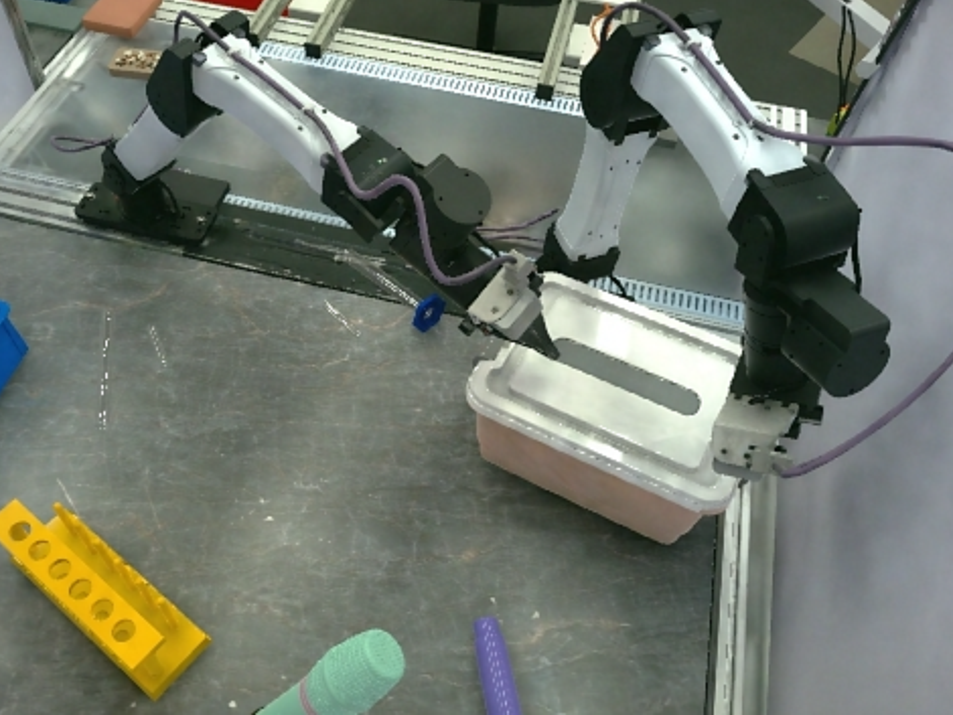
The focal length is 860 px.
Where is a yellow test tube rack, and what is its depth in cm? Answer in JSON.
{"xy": [132, 618], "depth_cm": 81.9}
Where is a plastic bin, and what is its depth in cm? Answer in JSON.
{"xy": [662, 511], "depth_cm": 90.4}
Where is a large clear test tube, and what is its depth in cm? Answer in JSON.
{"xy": [106, 393], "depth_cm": 106.1}
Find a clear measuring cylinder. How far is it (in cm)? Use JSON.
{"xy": [428, 319], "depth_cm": 114.7}
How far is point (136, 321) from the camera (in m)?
1.153
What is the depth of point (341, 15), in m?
1.584
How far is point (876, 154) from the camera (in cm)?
101.3
